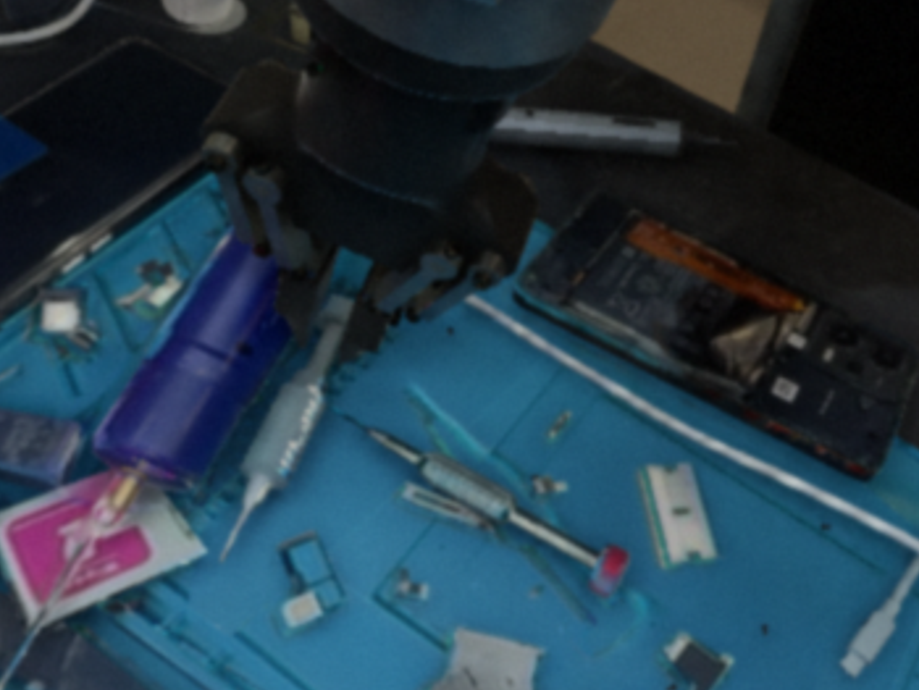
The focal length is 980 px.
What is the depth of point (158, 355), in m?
0.34
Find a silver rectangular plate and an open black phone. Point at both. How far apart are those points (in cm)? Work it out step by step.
Silver rectangular plate: at (691, 505), depth ≈ 37.0 cm
Open black phone: at (686, 300), depth ≈ 42.2 cm
Offset across the image ≈ 7.8 cm
Depth offset = 42.2 − 37.0 = 5.2 cm
Straight-line distance = √(offset across the image² + depth offset²) = √(7.8² + 5.2²) = 9.4 cm
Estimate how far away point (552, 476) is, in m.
0.37
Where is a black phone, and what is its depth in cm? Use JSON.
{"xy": [27, 224], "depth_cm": 38.6}
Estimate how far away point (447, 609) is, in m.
0.33
